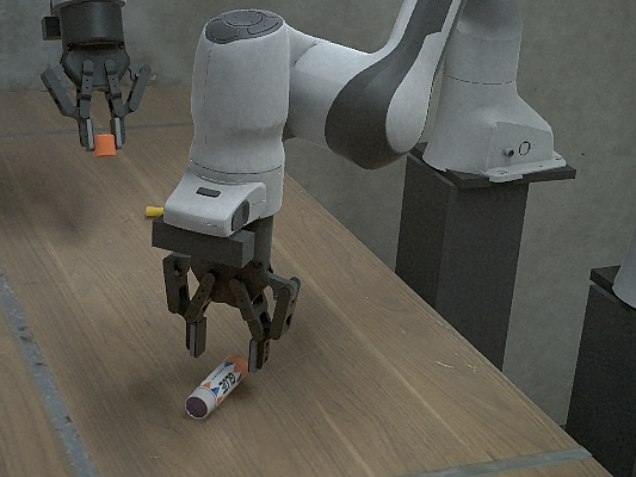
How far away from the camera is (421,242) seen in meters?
1.977

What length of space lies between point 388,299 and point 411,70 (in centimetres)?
43.0

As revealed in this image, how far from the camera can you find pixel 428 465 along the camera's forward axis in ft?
3.817

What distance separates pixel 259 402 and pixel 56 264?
39.4 centimetres

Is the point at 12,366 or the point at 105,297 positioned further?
the point at 105,297

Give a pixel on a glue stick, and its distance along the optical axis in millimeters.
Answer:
(210, 392), 1209 millimeters

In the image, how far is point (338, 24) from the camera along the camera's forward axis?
2341mm

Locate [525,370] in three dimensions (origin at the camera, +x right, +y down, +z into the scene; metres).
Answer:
(0.468, 0.297, 2.841)

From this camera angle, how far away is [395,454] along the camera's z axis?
117.6cm

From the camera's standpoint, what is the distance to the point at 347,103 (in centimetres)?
110.5

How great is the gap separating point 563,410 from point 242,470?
192.0 cm

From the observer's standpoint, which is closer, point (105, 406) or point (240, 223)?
point (240, 223)

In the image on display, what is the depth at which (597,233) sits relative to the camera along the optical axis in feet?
9.078

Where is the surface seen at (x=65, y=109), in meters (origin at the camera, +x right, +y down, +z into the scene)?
(-0.301, -0.154, 1.491)

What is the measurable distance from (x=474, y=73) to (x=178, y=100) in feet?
1.870

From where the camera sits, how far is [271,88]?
1102 millimetres

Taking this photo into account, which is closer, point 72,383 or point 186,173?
point 186,173

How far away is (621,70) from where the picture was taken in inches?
103.31
